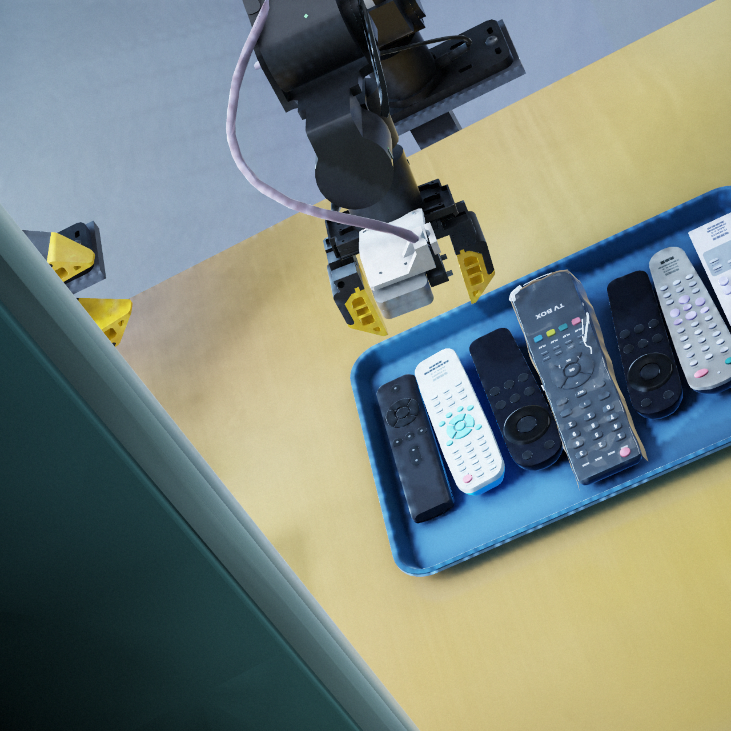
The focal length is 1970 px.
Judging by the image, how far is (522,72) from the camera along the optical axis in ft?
6.151

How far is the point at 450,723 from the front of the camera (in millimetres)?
1431

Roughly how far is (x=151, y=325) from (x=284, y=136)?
143.2cm

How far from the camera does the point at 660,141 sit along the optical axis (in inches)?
68.00

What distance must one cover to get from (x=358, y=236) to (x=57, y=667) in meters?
0.617

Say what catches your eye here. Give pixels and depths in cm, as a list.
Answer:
- white remote (444, 401): 160.5 cm
- dark grey remote (569, 353): 157.4 cm

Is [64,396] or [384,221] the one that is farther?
[384,221]

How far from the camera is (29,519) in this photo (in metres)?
0.908

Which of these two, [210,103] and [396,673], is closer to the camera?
[396,673]

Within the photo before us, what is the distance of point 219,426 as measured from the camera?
1.736m

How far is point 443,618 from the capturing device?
4.904ft

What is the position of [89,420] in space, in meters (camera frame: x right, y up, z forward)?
(-0.123, -0.025, 0.878)

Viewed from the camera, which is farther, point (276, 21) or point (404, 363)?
point (404, 363)

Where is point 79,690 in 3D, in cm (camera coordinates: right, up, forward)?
(-14.4, -16.3, 99.1)

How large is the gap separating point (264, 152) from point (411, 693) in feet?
6.214

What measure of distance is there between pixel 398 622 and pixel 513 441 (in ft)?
0.553

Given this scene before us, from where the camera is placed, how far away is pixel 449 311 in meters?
1.675

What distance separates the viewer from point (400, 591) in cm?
152.9
